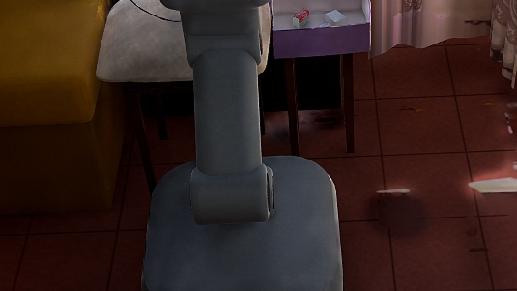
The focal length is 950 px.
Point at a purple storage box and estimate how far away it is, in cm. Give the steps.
Pixel: (289, 38)
Opposite edges: (271, 22), (370, 14)
Apparent size = √((370 - 271)² + (22 - 14)²) = 99 px
Actual size ≈ 33.2 cm
Distance from the camera = focal length × actual size / apparent size = 950 × 33.2 / 99 = 318.6 cm
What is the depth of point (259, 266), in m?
2.677
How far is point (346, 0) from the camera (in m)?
3.173
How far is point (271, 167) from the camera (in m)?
2.966
